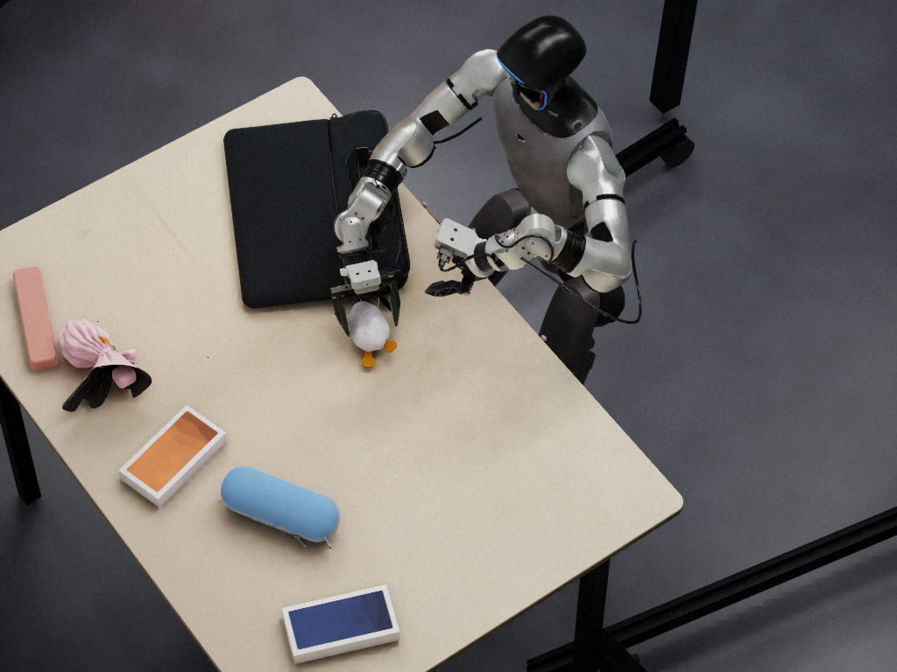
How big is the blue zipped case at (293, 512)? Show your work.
Physical span ~ 20.3 cm
Edges: (221, 485), (336, 529)
Span in pixels = sqrt((336 - 221)**2 + (529 - 485)**2) = 123 px
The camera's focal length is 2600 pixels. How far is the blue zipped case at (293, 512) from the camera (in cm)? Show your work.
Distance = focal length * physical span / span in pixels = 2600 * 20.3 / 123 = 429.1 cm
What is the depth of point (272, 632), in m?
4.141
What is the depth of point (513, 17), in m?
5.895
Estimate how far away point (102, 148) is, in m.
5.672
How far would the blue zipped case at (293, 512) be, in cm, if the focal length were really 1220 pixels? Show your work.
Distance = focal length * physical span / span in pixels = 1220 * 20.3 / 123 = 201.3 cm
